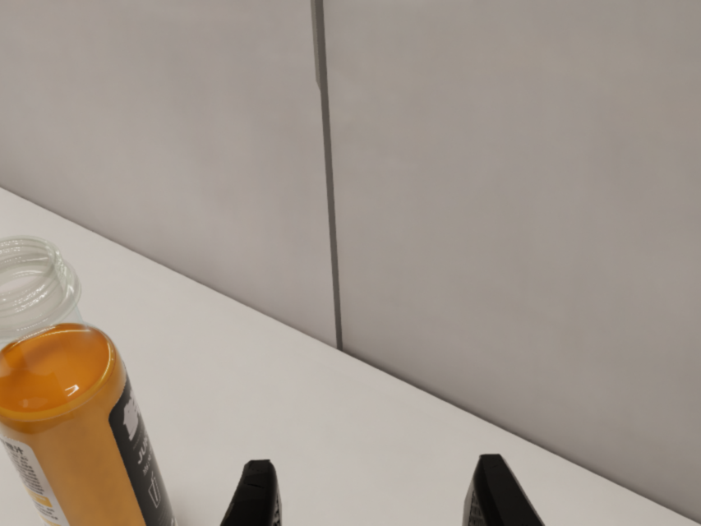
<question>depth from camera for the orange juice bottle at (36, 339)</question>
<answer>Roughly 26.9 centimetres.</answer>
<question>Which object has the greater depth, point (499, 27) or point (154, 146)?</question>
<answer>Point (154, 146).</answer>
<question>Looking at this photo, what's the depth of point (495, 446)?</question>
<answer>Roughly 42.7 centimetres.</answer>
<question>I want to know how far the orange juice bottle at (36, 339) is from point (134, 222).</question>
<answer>Roughly 28.5 centimetres.</answer>
